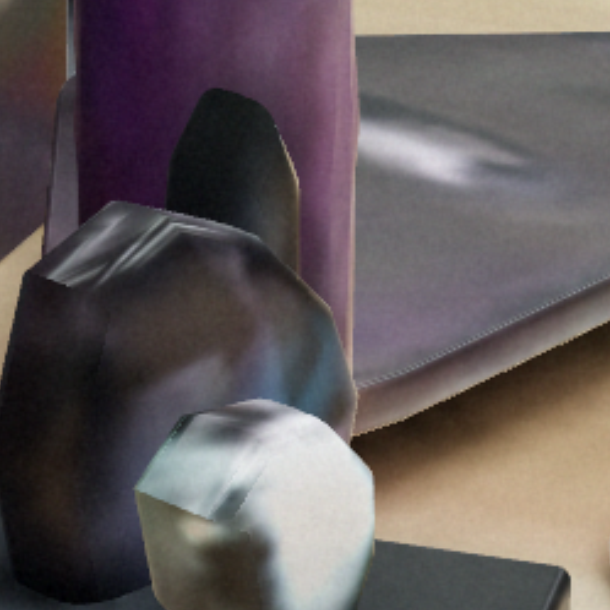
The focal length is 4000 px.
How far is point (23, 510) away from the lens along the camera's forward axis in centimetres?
47.8

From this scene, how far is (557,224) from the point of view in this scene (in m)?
0.64

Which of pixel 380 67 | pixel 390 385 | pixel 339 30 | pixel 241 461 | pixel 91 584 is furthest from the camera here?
pixel 380 67

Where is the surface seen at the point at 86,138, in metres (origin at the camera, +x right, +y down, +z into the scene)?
(-0.030, -0.023, 0.556)

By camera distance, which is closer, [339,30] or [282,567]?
[282,567]

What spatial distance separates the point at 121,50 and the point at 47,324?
83 mm

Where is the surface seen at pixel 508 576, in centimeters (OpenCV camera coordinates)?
(2.5, 3.3, 49.2)

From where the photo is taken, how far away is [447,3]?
81.3cm

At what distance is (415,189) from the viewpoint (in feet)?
2.15

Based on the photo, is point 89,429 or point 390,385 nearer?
point 89,429

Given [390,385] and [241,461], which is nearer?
[241,461]

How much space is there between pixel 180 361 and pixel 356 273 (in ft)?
0.47

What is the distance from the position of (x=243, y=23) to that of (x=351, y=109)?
2.7 cm

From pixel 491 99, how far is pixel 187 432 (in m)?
0.25

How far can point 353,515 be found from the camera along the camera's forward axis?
464 millimetres

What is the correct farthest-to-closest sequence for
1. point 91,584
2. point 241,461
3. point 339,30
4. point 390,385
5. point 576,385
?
point 576,385, point 390,385, point 339,30, point 91,584, point 241,461

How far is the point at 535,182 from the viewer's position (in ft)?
2.16

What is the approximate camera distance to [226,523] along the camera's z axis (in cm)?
44.9

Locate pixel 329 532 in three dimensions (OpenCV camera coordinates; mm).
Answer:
(3, 26, 461)

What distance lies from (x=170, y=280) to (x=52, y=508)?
30 millimetres

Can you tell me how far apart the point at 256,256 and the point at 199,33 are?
0.194 feet

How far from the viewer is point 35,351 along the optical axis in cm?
47.3

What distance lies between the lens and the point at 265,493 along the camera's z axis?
1.481 ft
